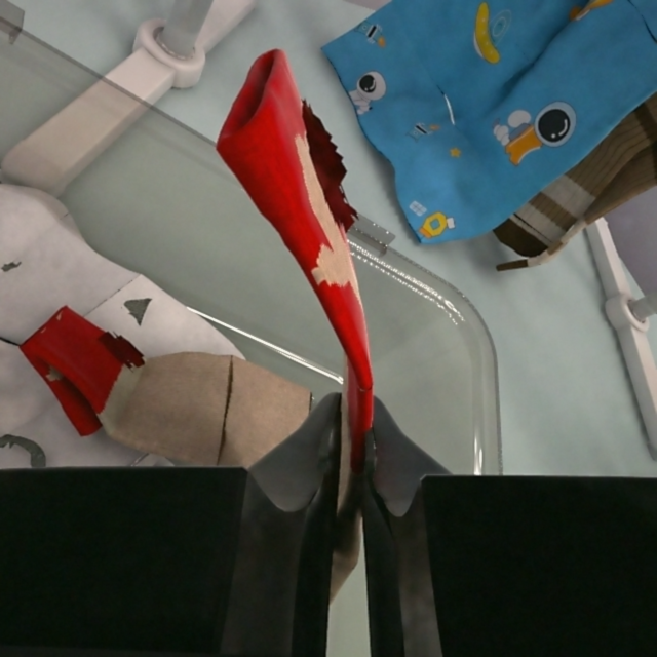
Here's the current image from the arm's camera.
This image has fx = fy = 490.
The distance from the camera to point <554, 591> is 3 cm.
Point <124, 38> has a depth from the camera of 40 cm.
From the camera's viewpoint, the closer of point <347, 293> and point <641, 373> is point <347, 293>.
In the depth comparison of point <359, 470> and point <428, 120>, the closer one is point <359, 470>.
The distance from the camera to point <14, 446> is 20 cm.
